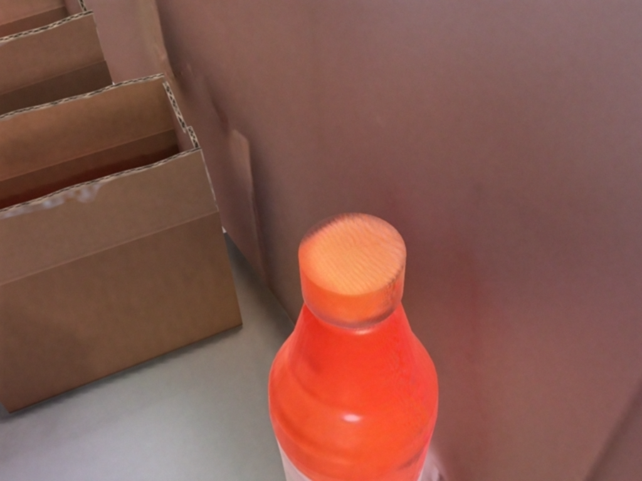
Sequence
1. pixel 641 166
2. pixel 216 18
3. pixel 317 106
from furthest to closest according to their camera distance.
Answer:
pixel 216 18 → pixel 317 106 → pixel 641 166

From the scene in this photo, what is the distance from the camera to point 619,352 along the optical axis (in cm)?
22.4

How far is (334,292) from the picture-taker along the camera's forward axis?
26.7cm

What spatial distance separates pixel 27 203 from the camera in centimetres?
43.9

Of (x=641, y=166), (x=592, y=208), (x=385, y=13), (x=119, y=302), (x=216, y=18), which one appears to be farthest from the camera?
(x=119, y=302)

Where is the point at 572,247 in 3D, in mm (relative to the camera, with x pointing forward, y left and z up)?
(223, -80, -2)

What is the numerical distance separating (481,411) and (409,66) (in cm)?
16.8

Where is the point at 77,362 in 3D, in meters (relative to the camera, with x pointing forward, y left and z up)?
(0.550, 0.191, -0.096)

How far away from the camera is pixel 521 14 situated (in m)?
0.200

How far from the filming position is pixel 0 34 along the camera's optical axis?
2.005 ft

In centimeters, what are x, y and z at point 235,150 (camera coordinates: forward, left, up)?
(54.1, 6.6, 6.9)

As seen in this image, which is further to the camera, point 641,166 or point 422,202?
point 422,202

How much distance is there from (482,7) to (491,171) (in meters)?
0.057

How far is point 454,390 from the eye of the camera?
352mm

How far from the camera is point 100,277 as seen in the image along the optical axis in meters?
0.496

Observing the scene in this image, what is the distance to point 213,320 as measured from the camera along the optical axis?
585mm

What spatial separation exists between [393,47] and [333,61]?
2.22 inches

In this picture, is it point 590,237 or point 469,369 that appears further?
point 469,369

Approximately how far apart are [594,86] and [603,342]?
0.088 meters

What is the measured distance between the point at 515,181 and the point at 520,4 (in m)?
0.060

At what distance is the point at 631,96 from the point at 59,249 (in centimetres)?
38.6

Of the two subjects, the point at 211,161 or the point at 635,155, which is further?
the point at 211,161

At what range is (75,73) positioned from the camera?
557 mm
